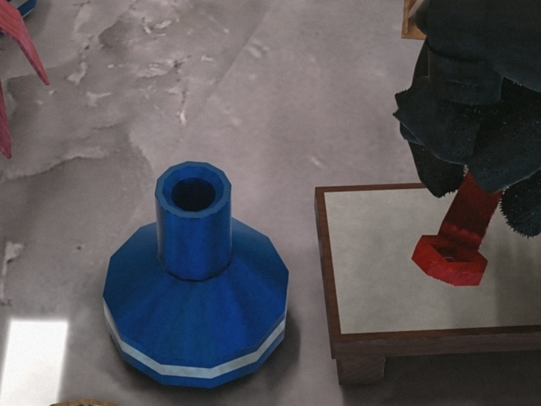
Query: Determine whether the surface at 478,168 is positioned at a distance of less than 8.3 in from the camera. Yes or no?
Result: No.
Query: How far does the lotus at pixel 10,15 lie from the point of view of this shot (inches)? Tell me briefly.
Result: Roughly 27.5 in from the viewpoint.
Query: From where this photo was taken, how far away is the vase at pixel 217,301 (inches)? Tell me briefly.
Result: Depth: 25.1 in.
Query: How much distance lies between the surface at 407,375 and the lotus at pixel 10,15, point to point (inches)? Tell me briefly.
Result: About 10.1 in apart.
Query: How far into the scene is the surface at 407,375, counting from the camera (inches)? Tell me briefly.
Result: Roughly 26.3 in.
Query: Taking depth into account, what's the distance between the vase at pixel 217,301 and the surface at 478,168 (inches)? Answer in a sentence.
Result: My estimate is 7.0 in.
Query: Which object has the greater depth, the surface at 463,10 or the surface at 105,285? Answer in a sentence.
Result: The surface at 105,285 is further.
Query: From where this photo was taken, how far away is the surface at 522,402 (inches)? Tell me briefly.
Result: Maybe 26.0 in.
